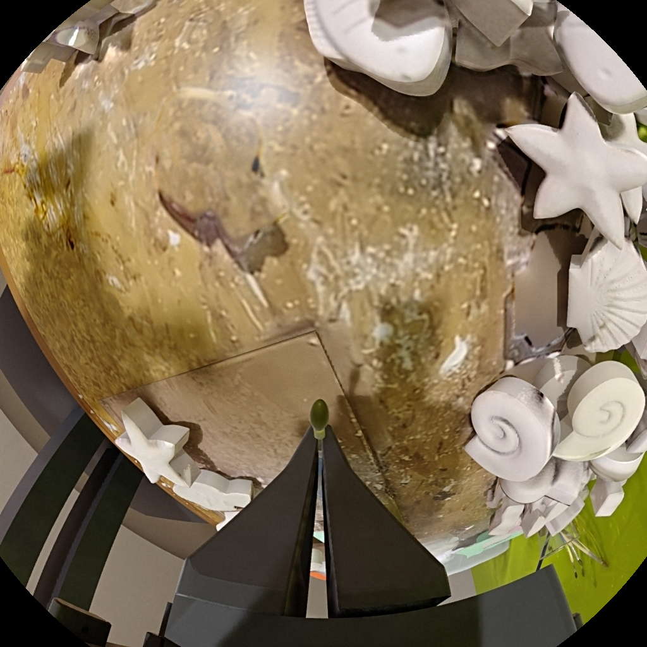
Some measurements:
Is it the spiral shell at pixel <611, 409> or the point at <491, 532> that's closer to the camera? The spiral shell at pixel <611, 409>
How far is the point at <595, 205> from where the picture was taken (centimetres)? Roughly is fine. 6 centimetres
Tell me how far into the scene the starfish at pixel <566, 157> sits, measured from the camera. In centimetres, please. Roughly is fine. 6 centimetres
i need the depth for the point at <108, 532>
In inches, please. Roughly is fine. 9 inches
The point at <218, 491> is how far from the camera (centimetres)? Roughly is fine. 18 centimetres
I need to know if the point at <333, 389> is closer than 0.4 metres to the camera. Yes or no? Yes
